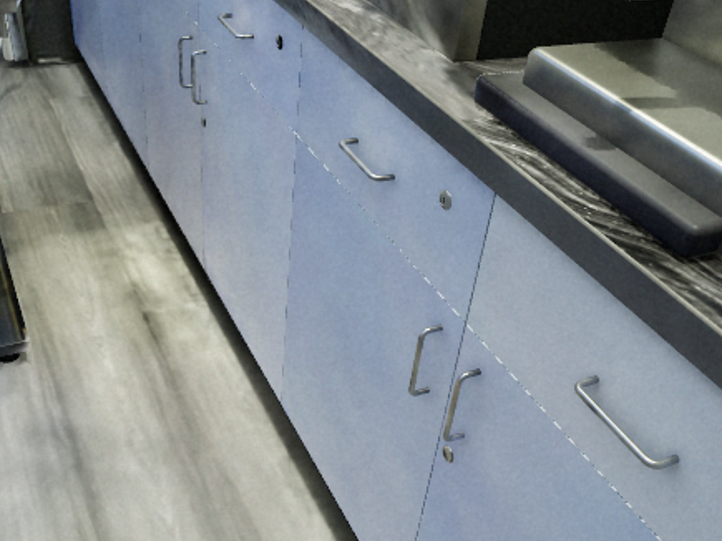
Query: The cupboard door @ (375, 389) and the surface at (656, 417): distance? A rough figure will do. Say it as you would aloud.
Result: two feet
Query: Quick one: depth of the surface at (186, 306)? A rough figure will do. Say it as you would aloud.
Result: six feet
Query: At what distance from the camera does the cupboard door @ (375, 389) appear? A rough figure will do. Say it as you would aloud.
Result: four feet
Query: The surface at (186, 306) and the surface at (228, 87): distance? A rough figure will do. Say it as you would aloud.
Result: two feet
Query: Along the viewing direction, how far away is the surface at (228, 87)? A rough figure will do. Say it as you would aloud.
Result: five feet
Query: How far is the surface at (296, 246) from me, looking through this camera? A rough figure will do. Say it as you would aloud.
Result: four feet
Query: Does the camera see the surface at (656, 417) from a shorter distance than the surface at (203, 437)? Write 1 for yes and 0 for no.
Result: 1
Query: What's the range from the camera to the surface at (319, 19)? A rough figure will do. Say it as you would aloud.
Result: four feet
